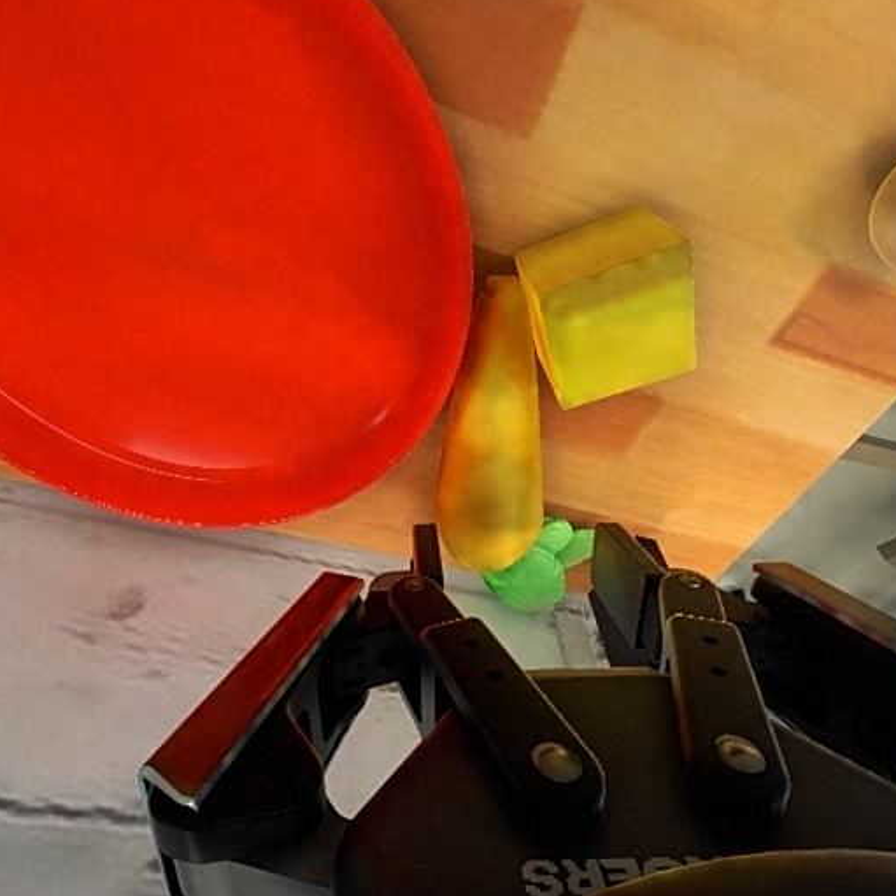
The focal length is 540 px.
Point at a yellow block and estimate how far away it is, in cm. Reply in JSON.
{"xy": [574, 286], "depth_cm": 13.9}
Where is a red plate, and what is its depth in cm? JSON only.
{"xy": [0, 53], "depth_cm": 13.3}
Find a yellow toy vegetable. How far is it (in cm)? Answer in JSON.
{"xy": [511, 551], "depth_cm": 20.1}
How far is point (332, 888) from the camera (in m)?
0.068
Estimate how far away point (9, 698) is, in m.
0.163
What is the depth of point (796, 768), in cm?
7.7
